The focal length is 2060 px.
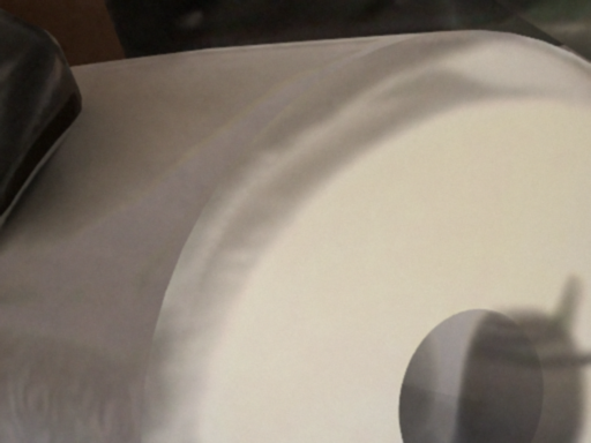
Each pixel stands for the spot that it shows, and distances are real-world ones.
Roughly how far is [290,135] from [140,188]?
0.142 feet

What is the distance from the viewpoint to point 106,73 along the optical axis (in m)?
0.58

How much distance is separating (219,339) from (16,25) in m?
0.13

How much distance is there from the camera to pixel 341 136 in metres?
0.47

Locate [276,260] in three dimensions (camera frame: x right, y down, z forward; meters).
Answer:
(-0.004, 0.009, 0.459)

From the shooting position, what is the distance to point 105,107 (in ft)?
1.77

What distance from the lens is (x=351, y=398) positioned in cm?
47.2

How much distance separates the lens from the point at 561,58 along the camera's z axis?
0.51 meters

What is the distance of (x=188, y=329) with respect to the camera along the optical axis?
1.468ft

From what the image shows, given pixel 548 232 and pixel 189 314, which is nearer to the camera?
pixel 189 314

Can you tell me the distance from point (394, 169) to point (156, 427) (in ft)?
0.27

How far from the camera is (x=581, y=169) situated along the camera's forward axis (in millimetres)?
508

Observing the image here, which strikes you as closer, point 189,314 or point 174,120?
point 189,314

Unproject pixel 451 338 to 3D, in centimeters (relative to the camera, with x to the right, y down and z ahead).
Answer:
(4.0, 3.0, 53.1)

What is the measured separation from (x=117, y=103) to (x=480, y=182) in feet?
0.34

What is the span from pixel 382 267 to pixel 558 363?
5.9cm

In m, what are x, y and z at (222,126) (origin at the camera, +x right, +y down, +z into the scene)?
(-0.017, -0.022, 0.476)

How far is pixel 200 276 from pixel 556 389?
0.351ft

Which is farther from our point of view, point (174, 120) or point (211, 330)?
point (174, 120)

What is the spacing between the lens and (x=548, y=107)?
19.76 inches

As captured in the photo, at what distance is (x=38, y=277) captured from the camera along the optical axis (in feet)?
1.65
